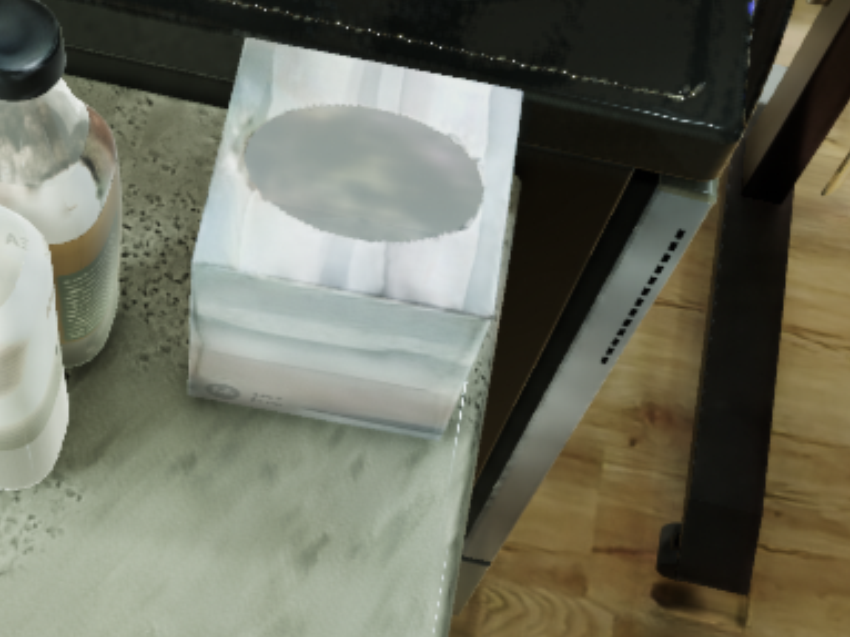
- the white box camera range: 60.6 cm
- the white box span across: 11.9 cm
